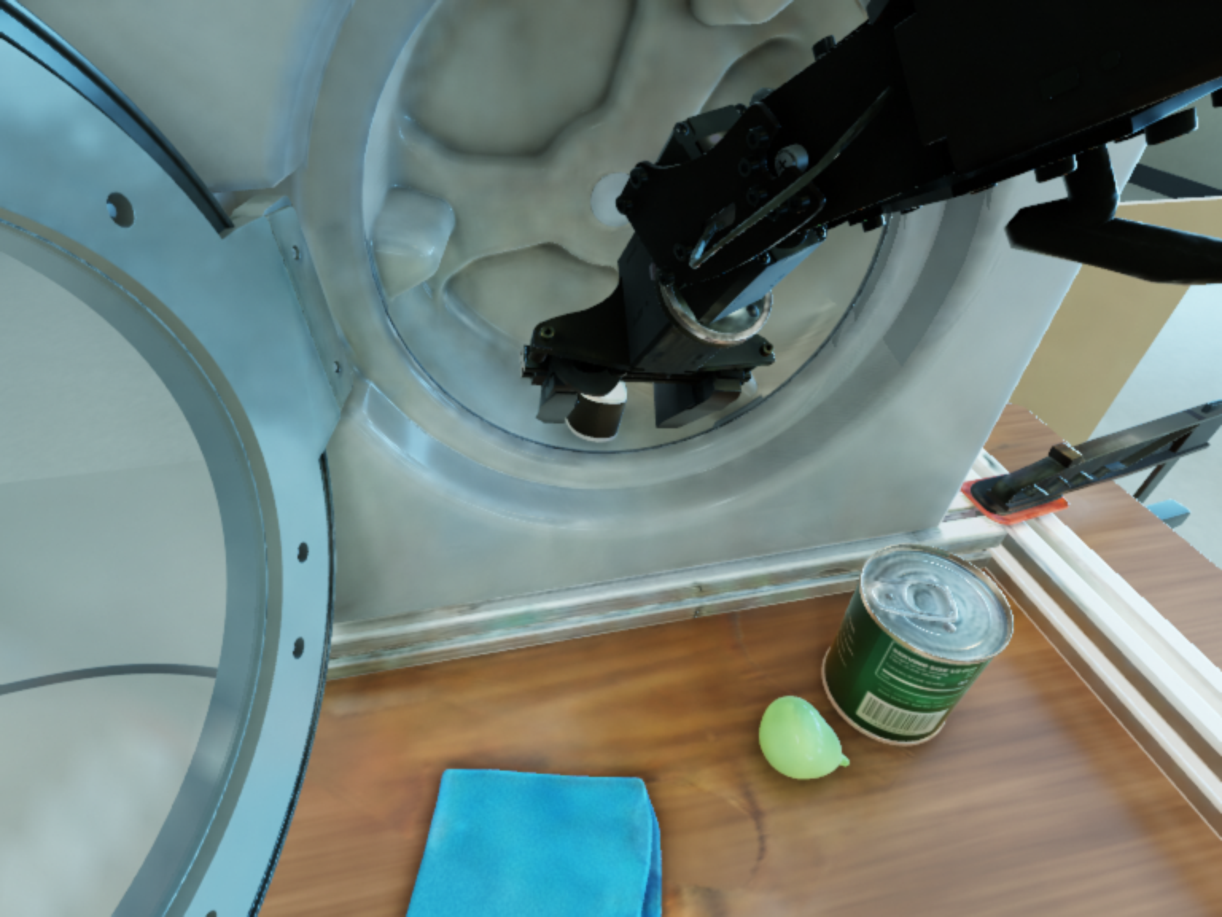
gripper aperture needed for the green lime? Reply in plain English. Answer: The green lime: about 35 millimetres.
How long is the green tin can @ 882,702 in reality? Reply in plain English. Answer: It's 105 millimetres long.
please estimate depth for the green tin can @ 882,702
Reply in plain English. Answer: That's 296 millimetres.
How far away does the green lime sit from the point where this was shot? Reply in plain English. Answer: It's 283 millimetres away.
